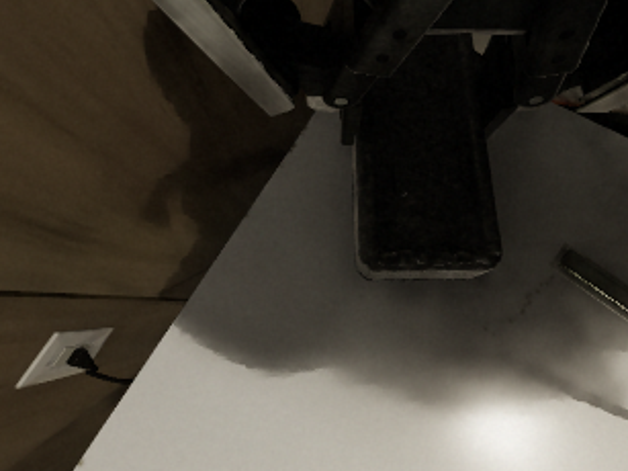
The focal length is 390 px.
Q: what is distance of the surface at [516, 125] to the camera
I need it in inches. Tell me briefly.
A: Roughly 7.1in from the viewpoint.
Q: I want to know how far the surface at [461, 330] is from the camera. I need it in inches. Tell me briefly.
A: Maybe 6.6in.
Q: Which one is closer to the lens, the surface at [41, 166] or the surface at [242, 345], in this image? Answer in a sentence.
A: The surface at [242, 345] sits closer.
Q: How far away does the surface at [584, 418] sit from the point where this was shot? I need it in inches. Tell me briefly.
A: 6.1in.
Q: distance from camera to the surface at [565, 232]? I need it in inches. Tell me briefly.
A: About 6.6in from the camera.
